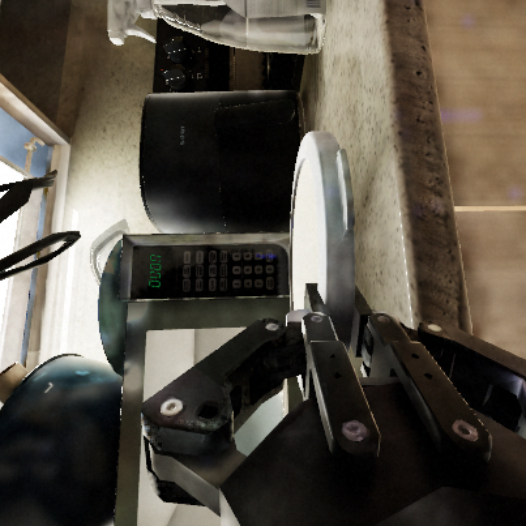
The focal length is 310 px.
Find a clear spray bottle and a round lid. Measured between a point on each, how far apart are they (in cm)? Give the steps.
Clear spray bottle: at (246, 21), depth ≈ 37.9 cm
Round lid: at (311, 257), depth ≈ 19.5 cm
Gap in the image plane ≈ 29.2 cm
Depth gap = 37.9 - 19.5 = 18.4 cm
Total distance = sqrt(gap in the image plane^2 + depth gap^2) = sqrt(29.2^2 + 18.4^2) = 34.5 cm
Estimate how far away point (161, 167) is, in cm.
52.4
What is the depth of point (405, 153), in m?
0.199
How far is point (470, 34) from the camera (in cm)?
26.0
